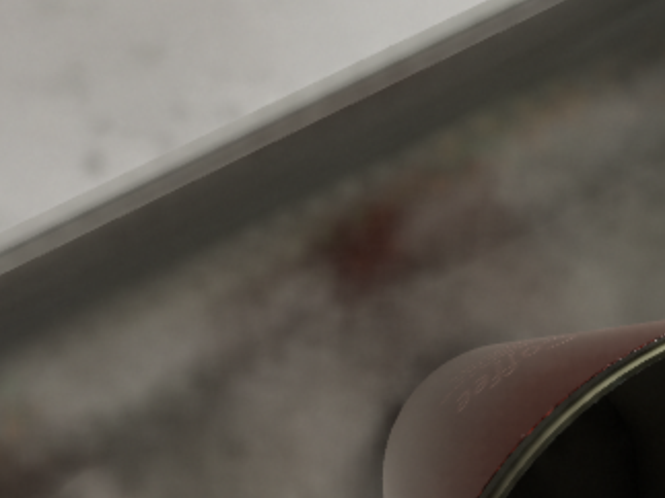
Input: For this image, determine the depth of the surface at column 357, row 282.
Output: around 230 millimetres
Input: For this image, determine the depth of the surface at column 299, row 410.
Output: around 229 millimetres
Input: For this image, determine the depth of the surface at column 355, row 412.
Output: around 229 millimetres
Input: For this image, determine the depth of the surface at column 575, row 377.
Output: around 84 millimetres
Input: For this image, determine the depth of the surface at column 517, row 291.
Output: around 233 millimetres
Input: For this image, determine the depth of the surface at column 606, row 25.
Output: around 194 millimetres
